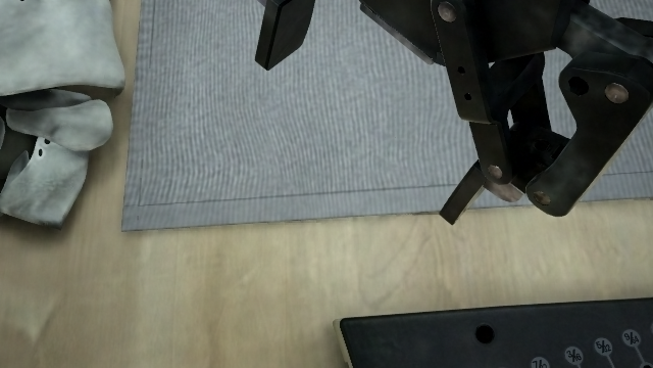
I'm checking: the surface at (31,32) further than 63 cm from the camera?
[A] Yes [B] No
Answer:
[B] No
Could you estimate how far the surface at (402,227) is from the camera?
[A] 90.6 cm [B] 41.6 cm [C] 61.4 cm
Answer:
[B] 41.6 cm
Estimate the distance between the camera and the surface at (366,278).
[A] 123.3 cm [B] 40.5 cm [C] 70.7 cm
Answer:
[B] 40.5 cm
Depth of the surface at (318,49) from the viewer?
[A] 73.9 cm [B] 46.8 cm
Answer:
[B] 46.8 cm
